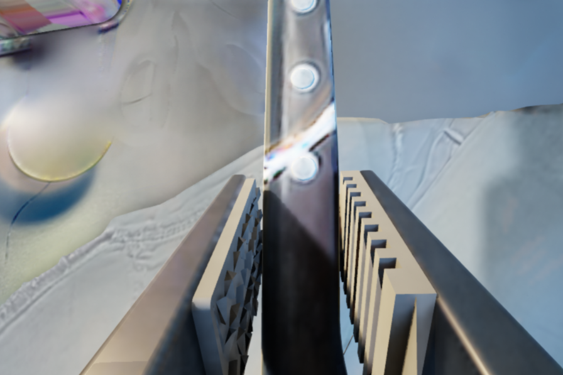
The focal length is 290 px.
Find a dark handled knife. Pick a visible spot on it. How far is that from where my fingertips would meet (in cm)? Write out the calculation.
Where the fingertips would meet: pixel (302, 220), depth: about 6.8 cm
Dark handled knife: pixel (291, 345), depth: about 5.8 cm
Ahead = object depth - fingertip depth = 5.8 - 6.8 = -1.0 cm
Right of the fingertips: about -0.3 cm
Down from the fingertips: about 2.5 cm
Total distance = sqrt(ahead^2 + right^2 + down^2) = sqrt((-1.0)^2 + (-0.3)^2 + 2.5^2) = 2.7 cm
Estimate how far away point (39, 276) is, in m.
0.177
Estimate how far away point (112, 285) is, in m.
0.172
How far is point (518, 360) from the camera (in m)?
0.022
